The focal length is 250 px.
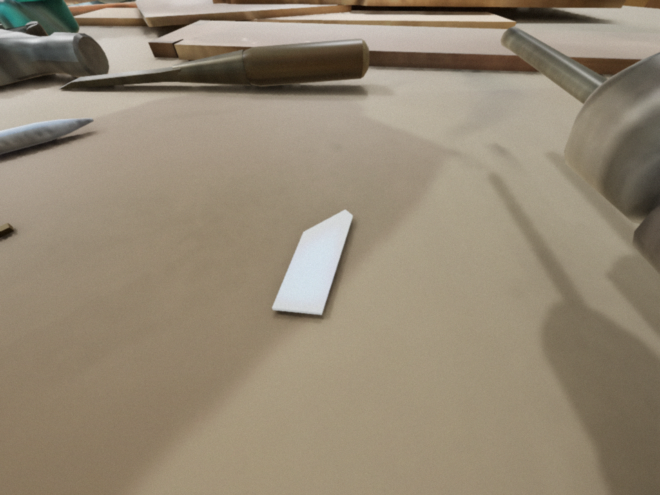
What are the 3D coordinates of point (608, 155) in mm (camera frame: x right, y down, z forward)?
(55, -18, 48)

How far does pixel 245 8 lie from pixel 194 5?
0.076 metres

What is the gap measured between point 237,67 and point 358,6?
0.397 metres

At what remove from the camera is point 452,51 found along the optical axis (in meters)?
0.217

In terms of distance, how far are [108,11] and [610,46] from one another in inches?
24.17

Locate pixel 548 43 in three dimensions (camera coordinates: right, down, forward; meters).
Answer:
(0.214, -0.200, 0.241)

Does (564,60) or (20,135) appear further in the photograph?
(20,135)

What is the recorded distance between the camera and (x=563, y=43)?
24.2 centimetres

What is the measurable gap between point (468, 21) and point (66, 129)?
1.508ft

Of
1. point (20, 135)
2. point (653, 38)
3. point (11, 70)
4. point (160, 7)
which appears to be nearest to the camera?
point (20, 135)

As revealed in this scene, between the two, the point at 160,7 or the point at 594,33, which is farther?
the point at 160,7

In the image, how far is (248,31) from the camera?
0.260 m

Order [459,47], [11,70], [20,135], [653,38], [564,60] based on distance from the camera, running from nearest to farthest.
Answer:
[564,60] < [20,135] < [11,70] < [459,47] < [653,38]

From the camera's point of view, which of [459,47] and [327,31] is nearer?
[459,47]

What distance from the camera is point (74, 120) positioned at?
0.426 ft

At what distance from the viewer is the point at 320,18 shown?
337 mm

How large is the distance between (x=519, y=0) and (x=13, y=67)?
0.596 meters

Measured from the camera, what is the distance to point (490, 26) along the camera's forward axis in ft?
1.122

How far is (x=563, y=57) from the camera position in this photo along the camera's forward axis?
7.6 centimetres

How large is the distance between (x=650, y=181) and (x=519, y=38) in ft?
0.281

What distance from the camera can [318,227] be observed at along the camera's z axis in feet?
0.288

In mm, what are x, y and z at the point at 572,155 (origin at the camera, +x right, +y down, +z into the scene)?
(56, -21, 57)

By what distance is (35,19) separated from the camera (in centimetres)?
25.0
